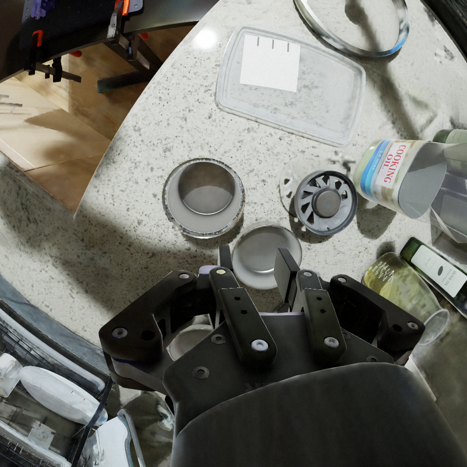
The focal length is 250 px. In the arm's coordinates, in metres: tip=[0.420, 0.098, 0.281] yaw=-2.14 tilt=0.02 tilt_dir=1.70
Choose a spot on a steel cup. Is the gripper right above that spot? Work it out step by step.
Steel cup: at (203, 193)
Where the gripper would land: (234, 192)
Gap right in the image ≈ -0.048 m
Gap up in the image ≈ -0.003 m
Image right, in the arm's axes = (cos(yaw), sin(yaw)) = (cos(-2.14), sin(-2.14)) = (-0.539, -0.842)
Image up, in the arm's axes = (-sin(yaw), cos(yaw)) = (0.842, -0.539)
Move = gap right × image right + gap up × image up = -0.048 × (-0.539, -0.842) + (-0.003) × (0.842, -0.539) = (0.023, 0.042) m
Goal = tip + move = (0.420, 0.098) + (0.023, 0.042) = (0.443, 0.140) m
Distance to move = √(0.023² + 0.042²) = 0.048 m
Lined up (within 0.02 m)? 0.048 ≥ 0.02, so no
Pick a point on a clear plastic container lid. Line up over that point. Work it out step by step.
Clear plastic container lid: at (269, 91)
Where the gripper would land: (234, 192)
Gap right in the image ≈ 0.042 m
Gap up in the image ≈ 0.160 m
Image right, in the arm's axes = (cos(yaw), sin(yaw)) = (cos(-2.14), sin(-2.14)) = (-0.539, -0.842)
Image up, in the arm's axes = (-sin(yaw), cos(yaw)) = (0.842, -0.539)
Move = gap right × image right + gap up × image up = 0.042 × (-0.539, -0.842) + 0.160 × (0.842, -0.539) = (0.112, -0.122) m
Goal = tip + move = (0.420, 0.098) + (0.112, -0.122) = (0.532, -0.024) m
Distance to move = √(0.112² + (-0.122)²) = 0.166 m
Lined up before the move (within 0.02 m)? 0.166 ≥ 0.02, so no
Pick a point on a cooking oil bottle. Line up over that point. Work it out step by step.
Cooking oil bottle: at (438, 192)
Where the gripper would land: (234, 192)
Gap right in the image ≈ 0.197 m
Gap up in the image ≈ 0.062 m
Image right, in the arm's axes = (cos(yaw), sin(yaw)) = (cos(-2.14), sin(-2.14)) = (-0.539, -0.842)
Image up, in the arm's axes = (-sin(yaw), cos(yaw)) = (0.842, -0.539)
Move = gap right × image right + gap up × image up = 0.197 × (-0.539, -0.842) + 0.062 × (0.842, -0.539) = (-0.054, -0.199) m
Goal = tip + move = (0.420, 0.098) + (-0.054, -0.199) = (0.366, -0.101) m
Distance to move = √((-0.054)² + (-0.199)²) = 0.206 m
Lined up before the move (within 0.02 m)? 0.206 ≥ 0.02, so no
